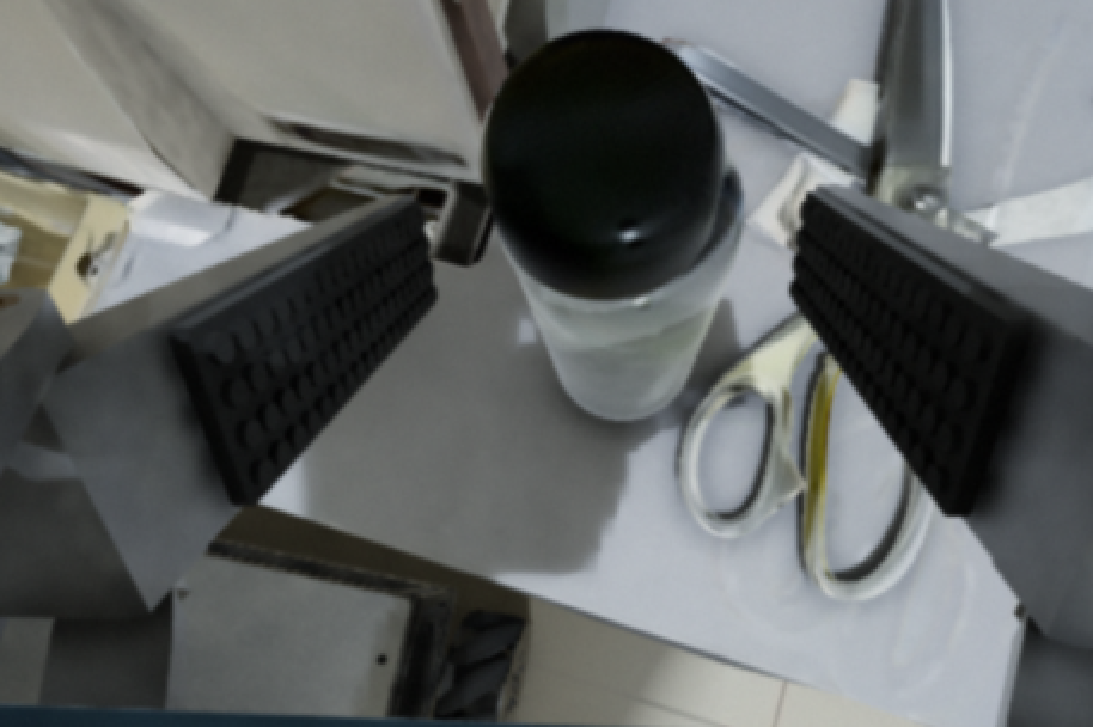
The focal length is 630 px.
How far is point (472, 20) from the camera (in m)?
0.144
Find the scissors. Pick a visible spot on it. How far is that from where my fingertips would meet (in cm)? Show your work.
Where the fingertips would meet: pixel (610, 239), depth ~ 12.8 cm
Scissors: pixel (912, 63), depth ~ 20.8 cm
Forward = object depth - fingertip depth = 20.8 - 12.8 = 8.0 cm
Right of the fingertips ~ 10.2 cm
Down from the fingertips ~ -8.5 cm
Distance = sqrt(forward**2 + right**2 + down**2) = sqrt(8.0**2 + 10.2**2 + (-8.5)**2) = 15.5 cm
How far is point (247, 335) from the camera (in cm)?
6.5
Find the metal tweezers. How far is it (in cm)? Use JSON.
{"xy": [819, 139], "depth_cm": 21.2}
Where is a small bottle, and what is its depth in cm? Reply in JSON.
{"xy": [599, 369], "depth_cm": 14.6}
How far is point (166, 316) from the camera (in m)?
0.058
